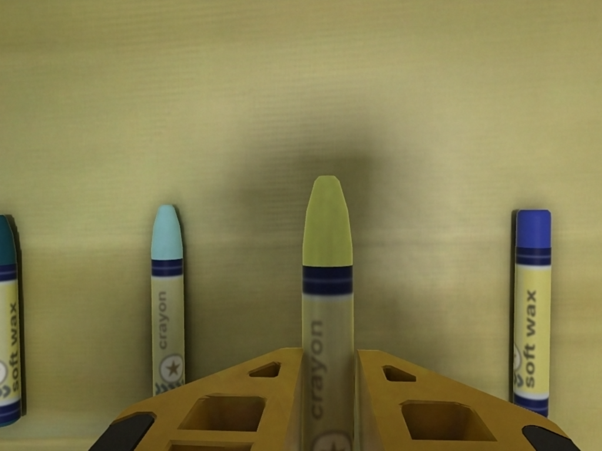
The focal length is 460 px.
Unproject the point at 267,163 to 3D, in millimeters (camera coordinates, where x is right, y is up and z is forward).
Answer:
(-11, 21, 156)

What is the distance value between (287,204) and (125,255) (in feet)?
0.195

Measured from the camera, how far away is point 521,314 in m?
0.145

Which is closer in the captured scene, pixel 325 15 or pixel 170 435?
pixel 170 435

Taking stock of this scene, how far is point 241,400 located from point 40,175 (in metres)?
0.128

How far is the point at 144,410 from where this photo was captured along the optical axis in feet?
0.225

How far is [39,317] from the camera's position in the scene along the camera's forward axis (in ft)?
0.533

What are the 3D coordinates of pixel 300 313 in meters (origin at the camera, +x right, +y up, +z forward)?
(0.000, -0.030, 0.157)

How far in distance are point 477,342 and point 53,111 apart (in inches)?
6.54

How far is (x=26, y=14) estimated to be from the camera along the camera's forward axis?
158mm

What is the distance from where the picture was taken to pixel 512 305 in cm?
15.3

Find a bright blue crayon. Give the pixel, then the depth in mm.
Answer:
(536, 283), 142 mm

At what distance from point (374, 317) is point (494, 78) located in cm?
8.9

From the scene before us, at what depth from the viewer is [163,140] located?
157mm

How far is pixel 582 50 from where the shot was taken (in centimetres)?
14.8

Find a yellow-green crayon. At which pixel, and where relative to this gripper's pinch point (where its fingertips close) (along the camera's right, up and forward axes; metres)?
[320,389], offset (-0.002, -0.002, -0.008)

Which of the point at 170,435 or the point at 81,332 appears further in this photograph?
the point at 81,332

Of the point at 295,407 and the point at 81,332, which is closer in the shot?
the point at 295,407

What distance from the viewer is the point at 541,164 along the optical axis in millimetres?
151
